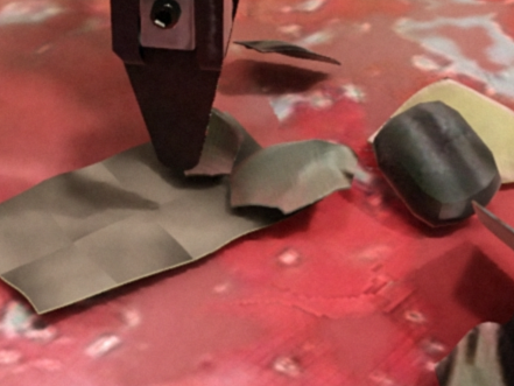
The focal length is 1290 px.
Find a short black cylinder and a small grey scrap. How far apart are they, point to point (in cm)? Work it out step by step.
Short black cylinder: at (436, 191), depth ≈ 25.9 cm
Small grey scrap: at (286, 172), depth ≈ 26.2 cm
Gap in the image plane ≈ 3.0 cm
Depth gap = 26.2 − 25.9 = 0.3 cm
Total distance = √(gap in the image plane² + depth gap²) = √(3.0² + 0.3²) = 3.0 cm
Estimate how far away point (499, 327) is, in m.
0.225
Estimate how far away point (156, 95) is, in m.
0.243
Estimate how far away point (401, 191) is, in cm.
26.5
